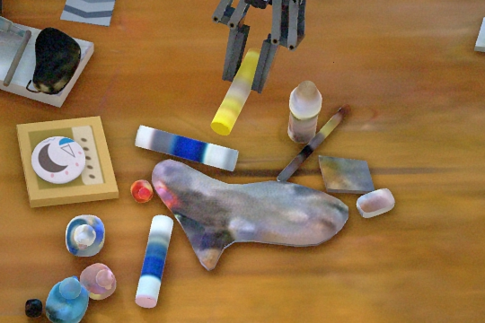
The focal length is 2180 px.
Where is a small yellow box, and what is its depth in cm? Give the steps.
Location: (90, 138)
Opposite edges: (23, 166), (109, 156)
Apparent span = √((109 - 23)² + (166 - 156)²) = 87 px
Physical span ≈ 9.2 cm
Distance = focal length · physical span / apparent span = 2180 · 9.2 / 87 = 230.5 cm
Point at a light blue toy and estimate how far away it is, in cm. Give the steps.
Location: (61, 297)
Opposite edges: (46, 299), (88, 299)
Apparent span = 88 - 46 = 42 px
Physical span ≈ 4.3 cm
Distance = focal length · physical span / apparent span = 2180 · 4.3 / 42 = 223.2 cm
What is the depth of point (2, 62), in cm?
238.7
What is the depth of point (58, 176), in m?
2.309
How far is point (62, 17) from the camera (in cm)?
244.5
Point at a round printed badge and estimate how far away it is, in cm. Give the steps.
Location: (55, 161)
Opposite edges: (31, 160), (85, 160)
Apparent span = 85 - 31 = 54 px
Physical span ≈ 5.7 cm
Distance = focal length · physical span / apparent span = 2180 · 5.7 / 54 = 230.1 cm
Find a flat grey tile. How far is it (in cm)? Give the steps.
Location: (343, 172)
Opposite edges: (321, 173), (370, 176)
Apparent span = √((370 - 321)² + (176 - 173)²) = 49 px
Physical span ≈ 5.3 cm
Distance = focal length · physical span / apparent span = 2180 · 5.3 / 49 = 235.8 cm
